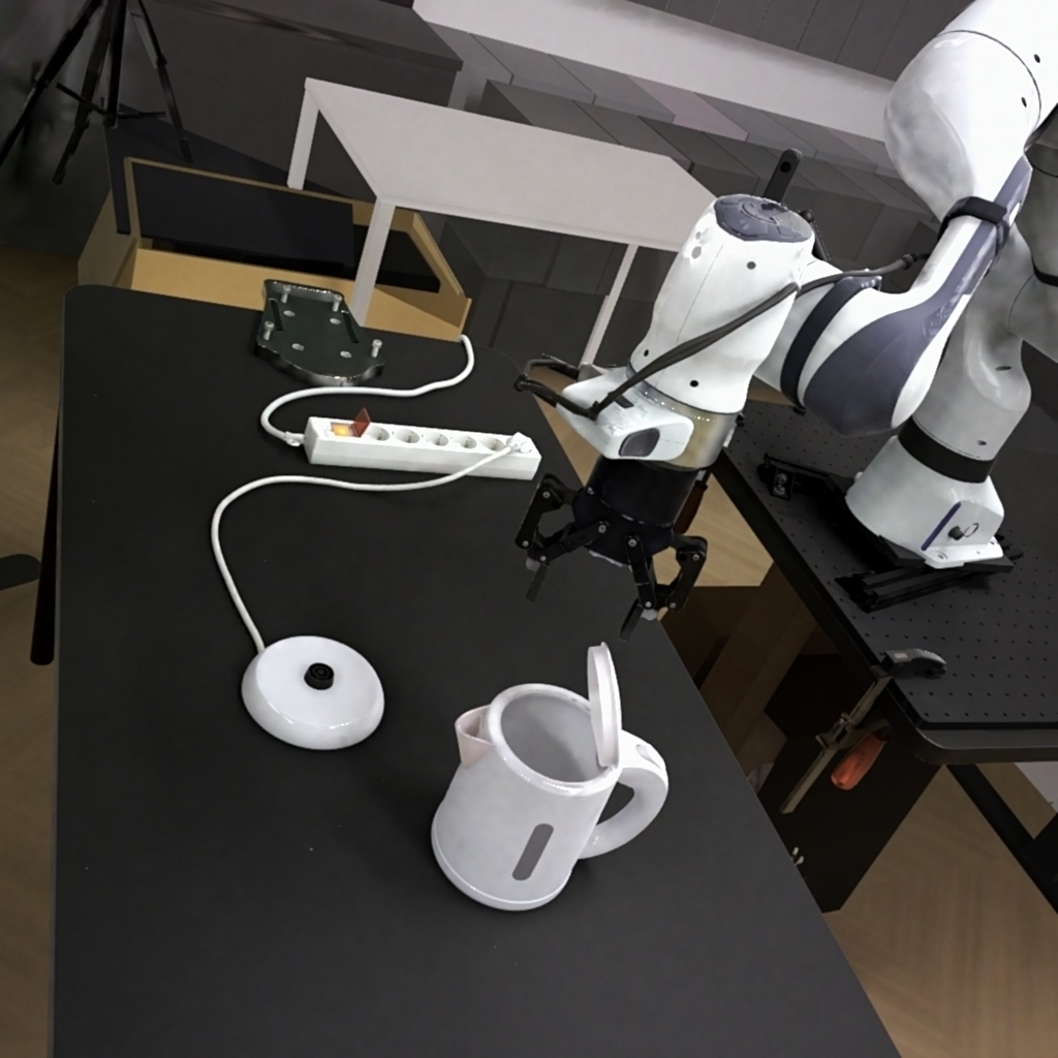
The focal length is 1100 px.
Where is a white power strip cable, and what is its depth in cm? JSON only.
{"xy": [271, 406], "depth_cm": 146.1}
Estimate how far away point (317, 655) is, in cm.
109.8
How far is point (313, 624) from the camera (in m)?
1.167
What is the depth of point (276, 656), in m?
1.078
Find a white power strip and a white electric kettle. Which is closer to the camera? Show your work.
White power strip: at (339, 442), depth ~ 139.5 cm
White electric kettle: at (529, 850), depth ~ 91.4 cm
Depths: 91.4 < 139.5
Closer to the camera: white electric kettle
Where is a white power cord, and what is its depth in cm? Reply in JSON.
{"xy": [226, 500], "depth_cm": 127.1}
